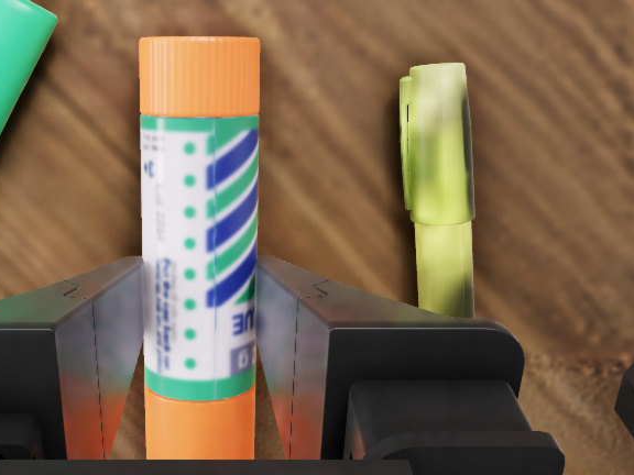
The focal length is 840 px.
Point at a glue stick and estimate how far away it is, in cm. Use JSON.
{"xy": [205, 309], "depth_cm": 18.0}
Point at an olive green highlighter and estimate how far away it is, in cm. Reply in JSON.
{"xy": [449, 257], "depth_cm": 19.4}
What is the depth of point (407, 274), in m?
0.21
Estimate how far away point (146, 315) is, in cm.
18.8
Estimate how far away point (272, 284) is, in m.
0.16
